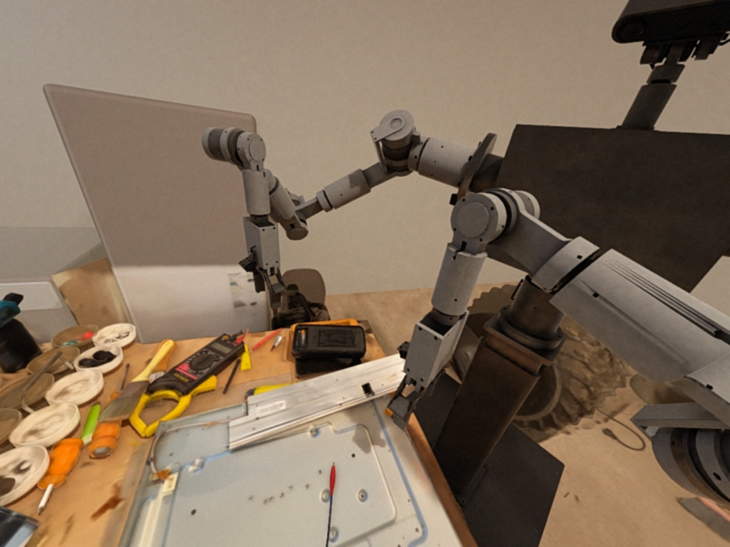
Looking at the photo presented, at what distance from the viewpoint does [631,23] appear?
0.35 metres

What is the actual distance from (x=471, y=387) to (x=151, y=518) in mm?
681

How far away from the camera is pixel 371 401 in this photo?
0.54 m

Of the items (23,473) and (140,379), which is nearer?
(23,473)

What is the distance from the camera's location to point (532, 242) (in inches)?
10.68

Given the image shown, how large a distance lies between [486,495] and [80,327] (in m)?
1.27

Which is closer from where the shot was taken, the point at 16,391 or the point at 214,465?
the point at 214,465

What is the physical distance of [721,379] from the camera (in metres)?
0.18

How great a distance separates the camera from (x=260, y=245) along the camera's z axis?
20.67 inches

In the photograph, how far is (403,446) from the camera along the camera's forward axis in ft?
1.51

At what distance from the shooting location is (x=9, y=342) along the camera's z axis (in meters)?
0.48

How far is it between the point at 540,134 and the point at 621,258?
1.105 feet

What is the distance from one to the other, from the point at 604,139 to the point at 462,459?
880 mm

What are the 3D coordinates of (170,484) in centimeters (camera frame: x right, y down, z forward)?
(-29.3, 31.8, 37.7)

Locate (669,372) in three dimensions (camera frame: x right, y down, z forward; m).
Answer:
(0.230, 0.075, 0.190)

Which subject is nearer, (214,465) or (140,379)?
(214,465)

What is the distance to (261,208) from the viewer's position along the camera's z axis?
514 mm
